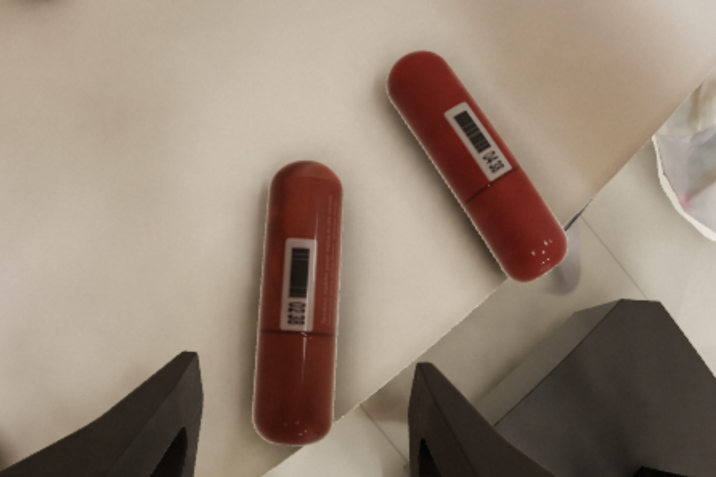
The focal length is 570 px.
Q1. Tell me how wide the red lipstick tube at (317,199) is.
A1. 0.8 inches or so.

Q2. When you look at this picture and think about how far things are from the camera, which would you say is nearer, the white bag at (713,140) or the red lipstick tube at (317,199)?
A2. That's the red lipstick tube.

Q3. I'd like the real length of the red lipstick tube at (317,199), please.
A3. Approximately 3.0 inches.

